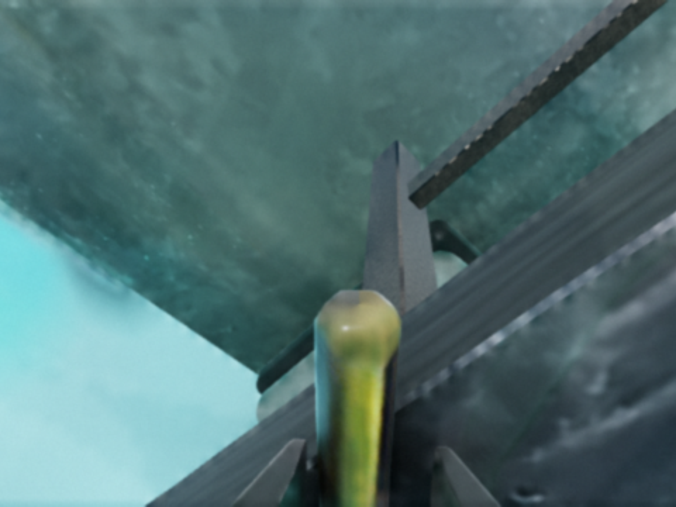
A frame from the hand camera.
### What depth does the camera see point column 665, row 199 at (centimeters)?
8.5 cm

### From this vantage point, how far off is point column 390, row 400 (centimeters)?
9.2 cm

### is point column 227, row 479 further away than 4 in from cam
yes

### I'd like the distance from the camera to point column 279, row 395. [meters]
0.900 m

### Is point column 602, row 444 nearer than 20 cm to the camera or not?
yes

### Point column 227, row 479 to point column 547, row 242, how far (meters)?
0.103 m

